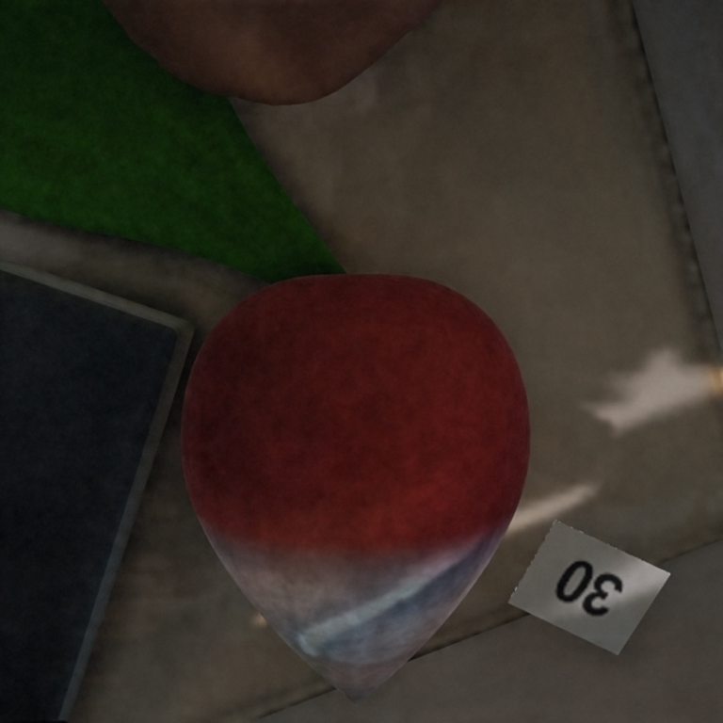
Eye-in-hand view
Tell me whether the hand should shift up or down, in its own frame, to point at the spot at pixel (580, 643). down
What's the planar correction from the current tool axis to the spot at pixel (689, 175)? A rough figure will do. 8cm right, 6cm up
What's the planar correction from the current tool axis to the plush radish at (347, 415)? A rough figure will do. 1cm left, 3cm up
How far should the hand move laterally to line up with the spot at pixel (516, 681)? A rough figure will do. 3cm right
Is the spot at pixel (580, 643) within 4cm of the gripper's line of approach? nope
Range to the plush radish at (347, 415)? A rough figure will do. 10cm
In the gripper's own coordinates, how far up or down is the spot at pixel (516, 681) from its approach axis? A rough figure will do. 6cm down
